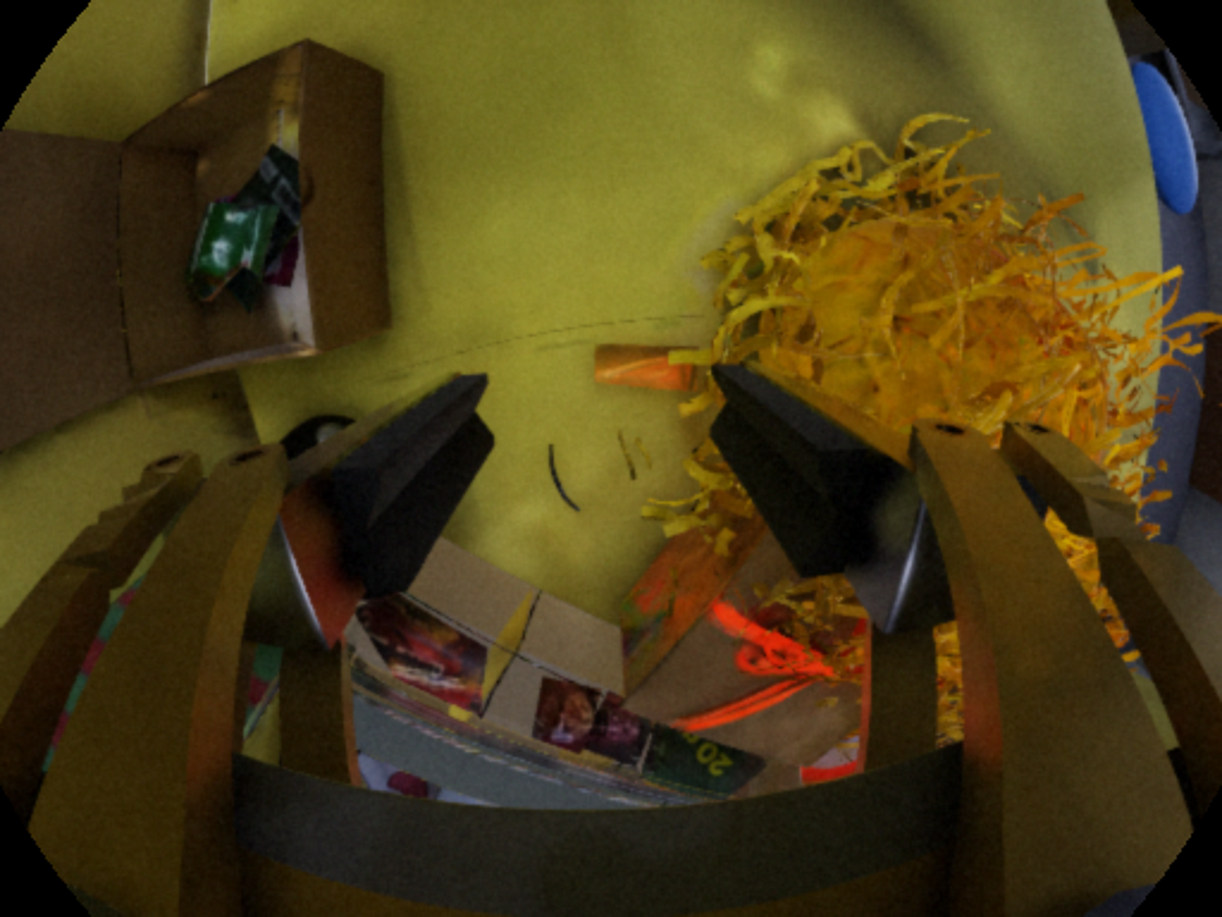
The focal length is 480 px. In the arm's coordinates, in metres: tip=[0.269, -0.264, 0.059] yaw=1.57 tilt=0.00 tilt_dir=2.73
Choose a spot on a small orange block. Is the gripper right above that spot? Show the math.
Small orange block: pixel (643, 364)
Where the gripper would land: (601, 370)
Error right in the picture ≈ 0.016 m
Error up in the picture ≈ 0.002 m
Picture right, in the arm's axes = (cos(yaw), sin(yaw)) = (cos(1.57), sin(1.57)) = (0.001, 1.000)
Picture up, in the arm's axes = (-sin(yaw), cos(yaw)) = (-1.000, 0.001)
Move = error right * picture right + error up * picture up = 0.016 * (0.001, 1.000) + 0.002 * (-1.000, 0.001) = (-0.002, 0.016) m
New position = tip + move = (0.269, -0.264) + (-0.002, 0.016) = (0.267, -0.248) m
Length of the move = sqrt((-0.002)^2 + 0.016^2) = 0.016 m
Lined up (within 0.02 m)? 0.016 < 0.02, so yes
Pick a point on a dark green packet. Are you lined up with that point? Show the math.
Dark green packet: pixel (275, 187)
Where the gripper would land: (601, 370)
Error right in the picture ≈ -0.125 m
Error up in the picture ≈ 0.088 m
Picture right, in the arm's axes = (cos(yaw), sin(yaw)) = (cos(1.57), sin(1.57)) = (0.001, 1.000)
Picture up, in the arm's axes = (-sin(yaw), cos(yaw)) = (-1.000, 0.001)
Move = error right * picture right + error up * picture up = -0.125 * (0.001, 1.000) + 0.088 * (-1.000, 0.001) = (-0.088, -0.125) m
New position = tip + move = (0.269, -0.264) + (-0.088, -0.125) = (0.181, -0.389) m
Length of the move = sqrt((-0.088)^2 + (-0.125)^2) = 0.153 m
Lined up (within 0.02 m)? 0.153 >= 0.02, so no
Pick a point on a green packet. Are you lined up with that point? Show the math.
Green packet: pixel (220, 247)
Where the gripper would land: (601, 370)
Error right in the picture ≈ -0.153 m
Error up in the picture ≈ 0.070 m
Picture right, in the arm's axes = (cos(yaw), sin(yaw)) = (cos(1.57), sin(1.57)) = (0.001, 1.000)
Picture up, in the arm's axes = (-sin(yaw), cos(yaw)) = (-1.000, 0.001)
Move = error right * picture right + error up * picture up = -0.153 * (0.001, 1.000) + 0.070 * (-1.000, 0.001) = (-0.070, -0.153) m
New position = tip + move = (0.269, -0.264) + (-0.070, -0.153) = (0.199, -0.417) m
Length of the move = sqrt((-0.070)^2 + (-0.153)^2) = 0.168 m
Lined up (within 0.02 m)? 0.168 >= 0.02, so no
